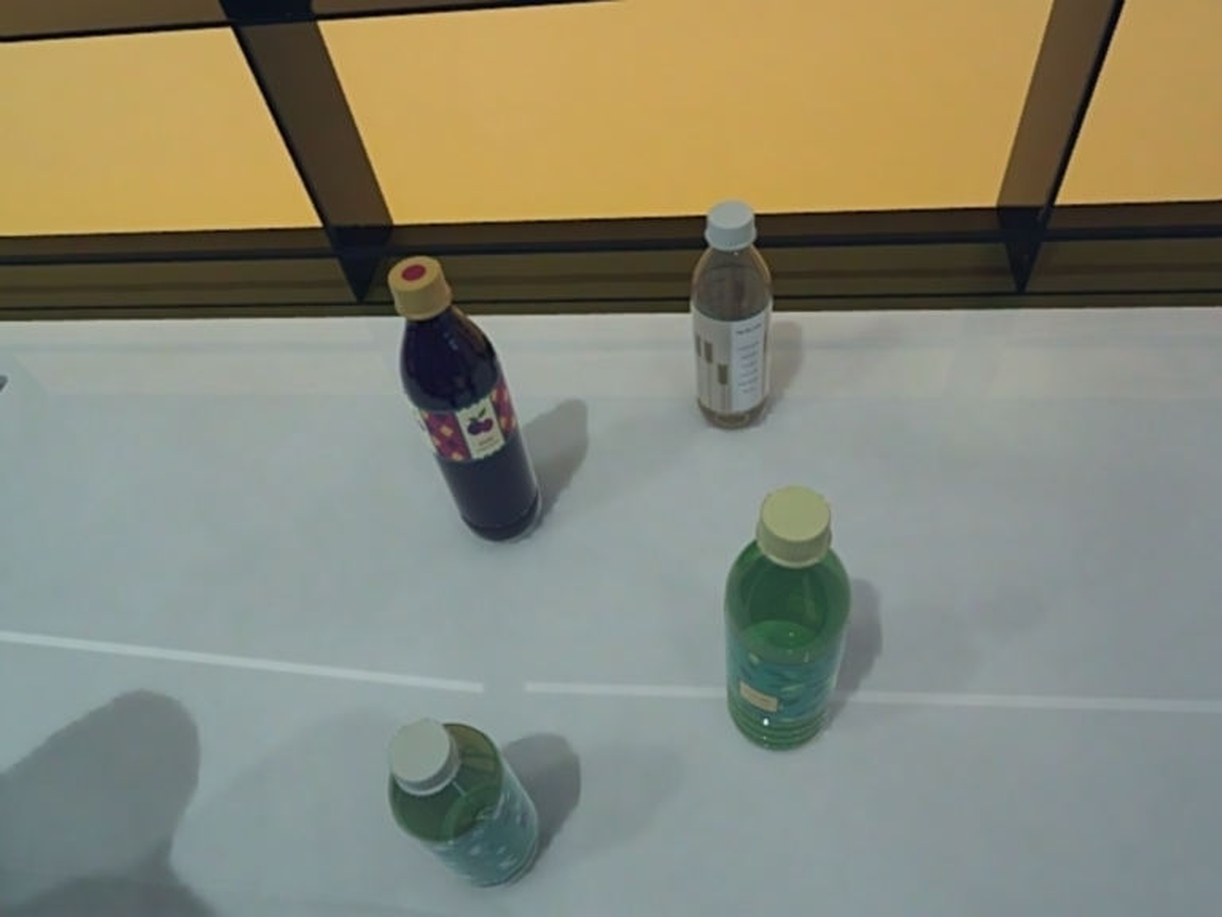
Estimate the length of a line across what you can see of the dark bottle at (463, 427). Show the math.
Physical span ≈ 6.0 cm
Edge pixels: (426, 440), (515, 410)
Span in the image = sqrt((515 - 426)^2 + (440 - 410)^2) = 94 px
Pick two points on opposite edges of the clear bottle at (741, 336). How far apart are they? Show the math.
Physical span ≈ 5.5 cm
Edge pixels: (692, 336), (769, 336)
Span in the image = 769 - 692 = 77 px
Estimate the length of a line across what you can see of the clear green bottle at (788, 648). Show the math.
Physical span ≈ 5.9 cm
Edge pixels: (724, 640), (841, 655)
Span in the image = sqrt((841 - 724)^2 + (655 - 640)^2) = 118 px
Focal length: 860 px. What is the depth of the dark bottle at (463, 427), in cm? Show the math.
Depth = focal length * physical span / span in the image = 860 * 6.0 / 94 = 54.9 cm
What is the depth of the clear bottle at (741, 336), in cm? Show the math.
Depth = focal length * physical span / span in the image = 860 * 5.5 / 77 = 61.4 cm
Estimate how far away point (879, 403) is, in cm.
68.3
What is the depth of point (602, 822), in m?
0.51
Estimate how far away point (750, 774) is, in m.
0.52
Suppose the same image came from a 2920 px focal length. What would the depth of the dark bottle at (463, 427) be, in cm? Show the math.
Depth = focal length * physical span / span in the image = 2920 * 6.0 / 94 = 186.4 cm
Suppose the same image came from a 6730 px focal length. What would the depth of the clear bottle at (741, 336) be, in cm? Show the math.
Depth = focal length * physical span / span in the image = 6730 * 5.5 / 77 = 480.7 cm
